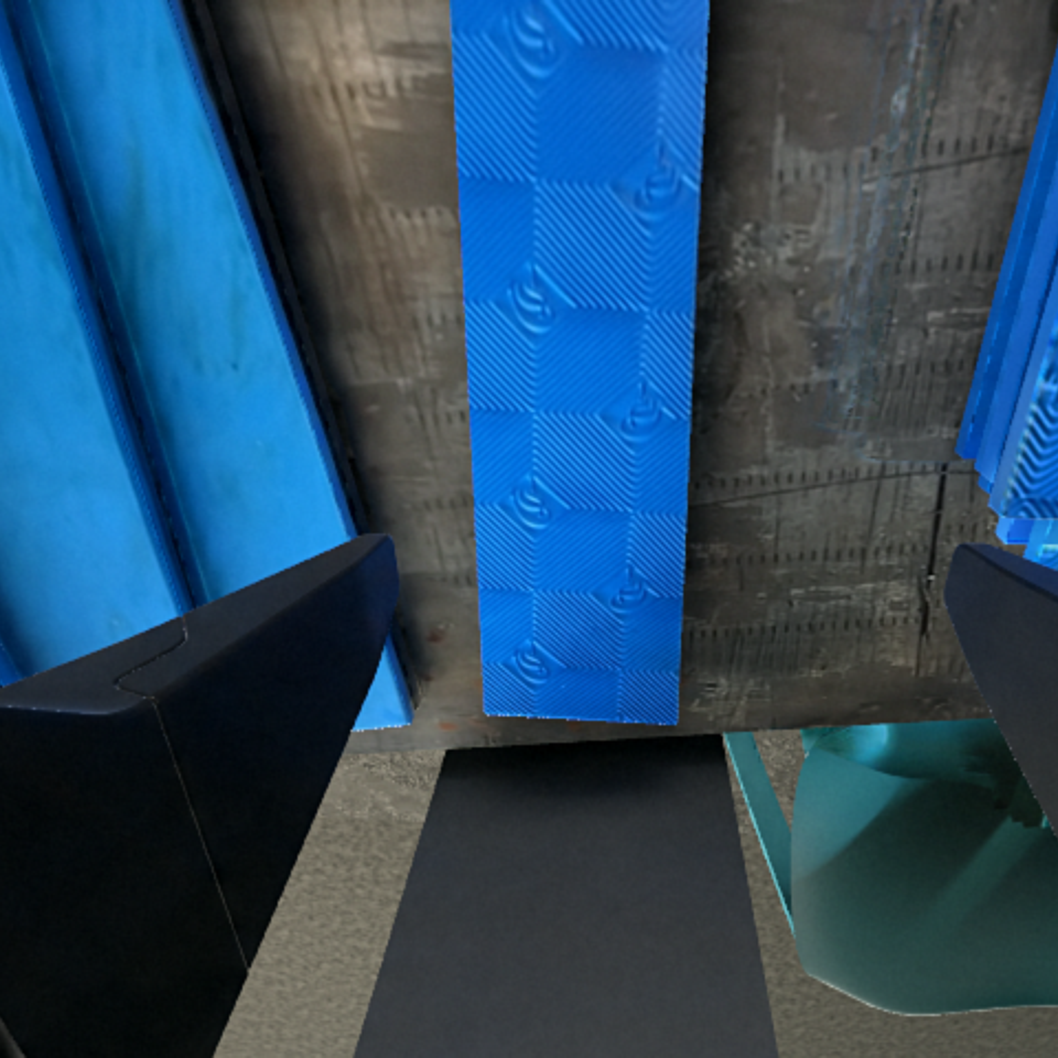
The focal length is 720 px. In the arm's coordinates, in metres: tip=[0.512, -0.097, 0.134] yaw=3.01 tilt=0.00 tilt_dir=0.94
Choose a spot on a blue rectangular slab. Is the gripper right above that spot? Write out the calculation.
Blue rectangular slab: at (181, 314)
Going straight down, the gripper lands at: (646, 367)
Offset right in the picture ≈ -0.149 m
Offset up in the picture ≈ 0.013 m
Picture right, in the arm's axes = (cos(yaw), sin(yaw)) = (cos(3.01), sin(3.01)) = (-0.991, 0.131)
Picture up, in the arm's axes = (-sin(yaw), cos(yaw)) = (-0.131, -0.991)
Move = offset right · picture right + offset up · picture up = -0.149 · (-0.991, 0.131) + 0.013 · (-0.131, -0.991) = (0.146, -0.032) m
New position = tip + move = (0.512, -0.097) + (0.146, -0.032) = (0.658, -0.129) m
Length of the move = √(0.146² + (-0.032)²) = 0.149 m
Lined up (within 0.02 m)? 0.149 ≥ 0.02, so no
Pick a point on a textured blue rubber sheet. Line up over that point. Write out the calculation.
Textured blue rubber sheet: at (616, 148)
Going straight down, the gripper lands at: (646, 367)
Offset right in the picture ≈ -0.010 m
Offset up in the picture ≈ 0.061 m
Picture right, in the arm's axes = (cos(yaw), sin(yaw)) = (cos(3.01), sin(3.01)) = (-0.991, 0.131)
Picture up, in the arm's axes = (-sin(yaw), cos(yaw)) = (-0.131, -0.991)
Move = offset right · picture right + offset up · picture up = -0.010 · (-0.991, 0.131) + 0.061 · (-0.131, -0.991) = (0.002, -0.062) m
New position = tip + move = (0.512, -0.097) + (0.002, -0.062) = (0.514, -0.159) m
Length of the move = √(0.002² + (-0.062)²) = 0.062 m
Lined up before the move (within 0.02 m)? 0.062 ≥ 0.02, so no
